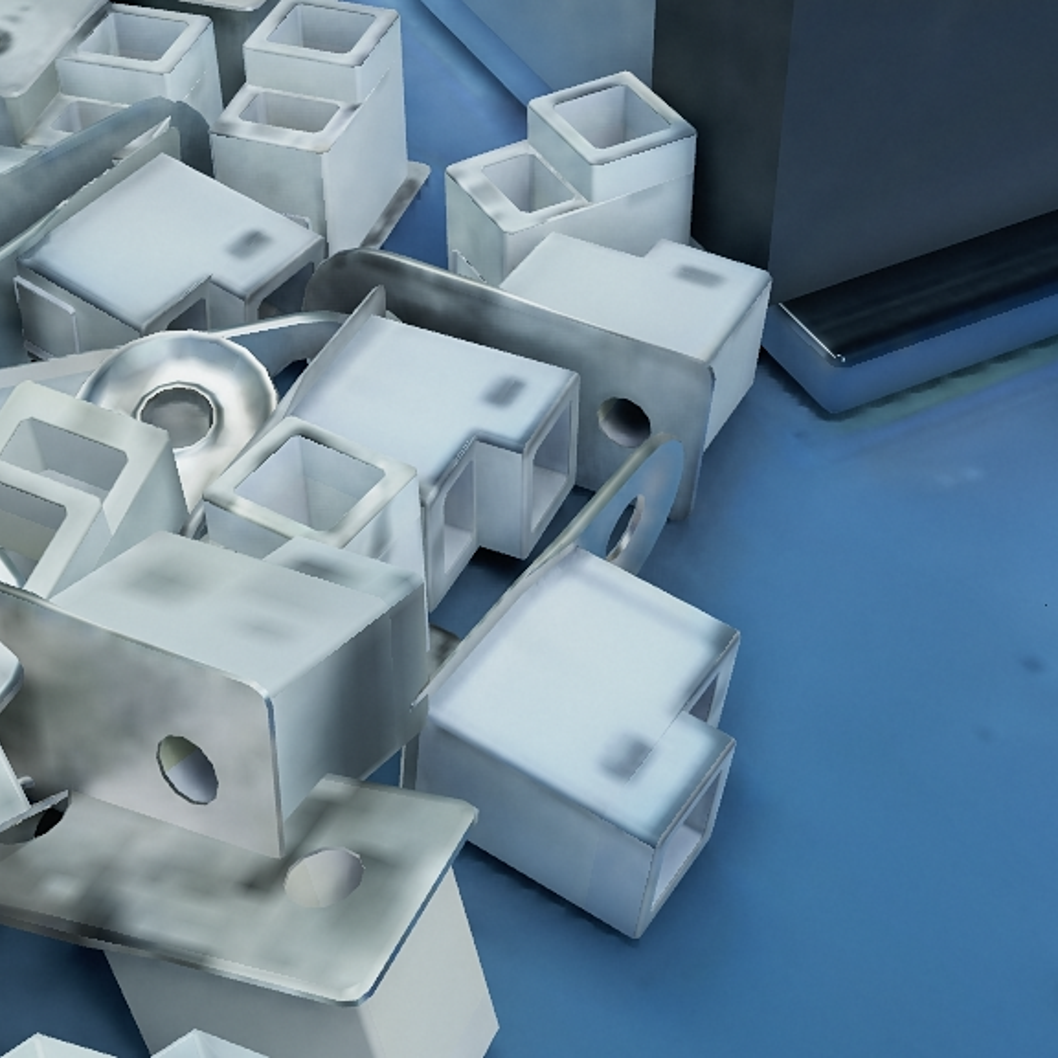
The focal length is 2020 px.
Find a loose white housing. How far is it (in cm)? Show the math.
Pixel: (627, 744)
Opposite edges: (506, 591), (734, 752)
Size in pixels = √((734 - 506)² + (752 - 591)²) = 279 px
Real size ≈ 2.4 cm
Depth = focal length × real size / size in pixels = 2020 × 2.4 / 279 = 17.4 cm
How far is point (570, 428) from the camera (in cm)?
19.9
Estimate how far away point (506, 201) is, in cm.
21.7
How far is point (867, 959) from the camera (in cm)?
16.7
